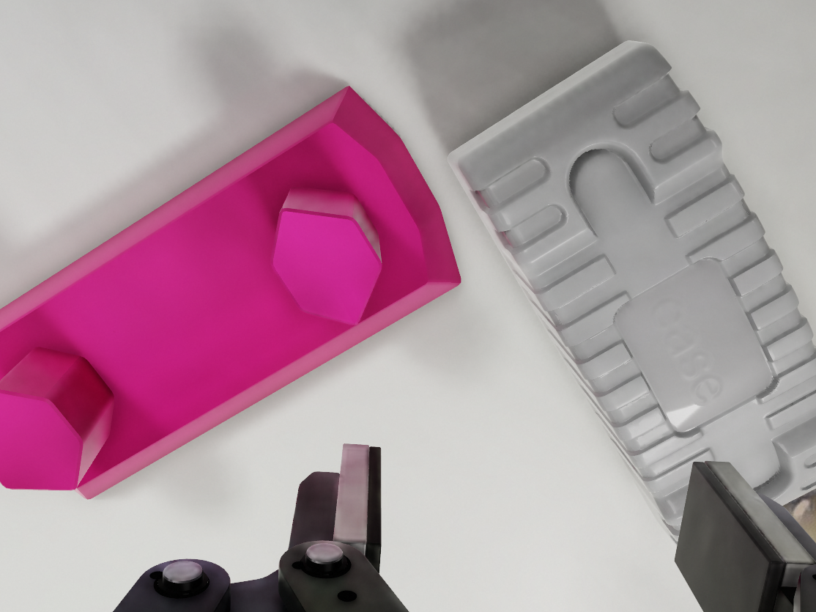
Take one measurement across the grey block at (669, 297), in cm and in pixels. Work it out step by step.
Real span: about 13.3 cm
Edge pixels: (548, 89), (788, 502)
Span in the image = sqrt((788 - 548)^2 + (502 - 89)^2) = 478 px
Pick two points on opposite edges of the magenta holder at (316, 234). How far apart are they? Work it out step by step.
Real span: about 6.5 cm
Edge pixels: (142, 217), (251, 405)
Span in the image = sqrt((251 - 142)^2 + (405 - 217)^2) = 217 px
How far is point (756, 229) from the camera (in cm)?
20.9
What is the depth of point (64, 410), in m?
0.228
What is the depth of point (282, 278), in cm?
21.4
